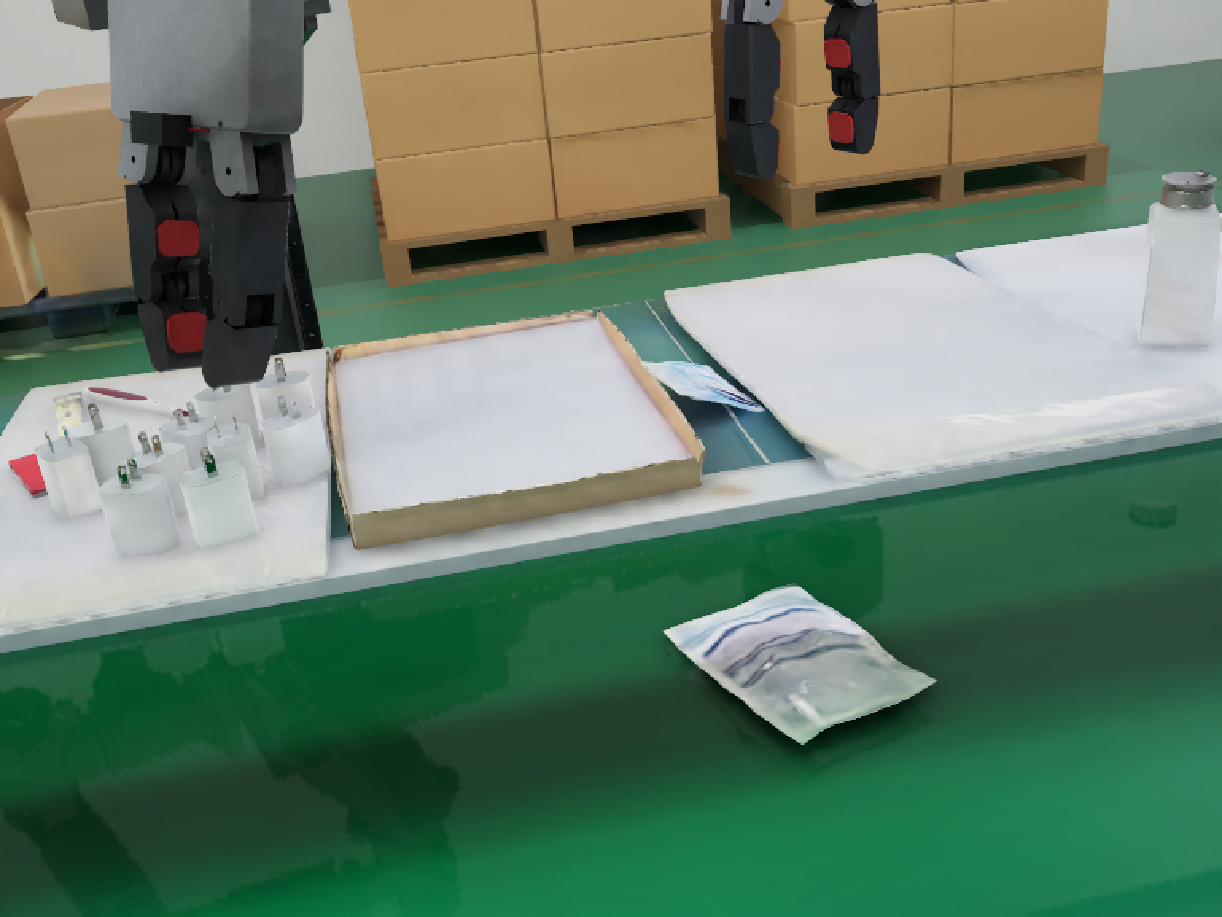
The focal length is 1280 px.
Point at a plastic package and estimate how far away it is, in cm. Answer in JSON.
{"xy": [817, 647], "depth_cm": 70.3}
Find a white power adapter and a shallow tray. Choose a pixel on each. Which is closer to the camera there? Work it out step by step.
White power adapter: at (303, 429), depth ≈ 92.1 cm
Shallow tray: at (428, 411), depth ≈ 102.9 cm
Compare the depths: 92.1 < 102.9
Closer to the camera: white power adapter
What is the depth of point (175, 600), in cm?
81.7
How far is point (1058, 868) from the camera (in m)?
0.563
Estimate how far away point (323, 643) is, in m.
0.780
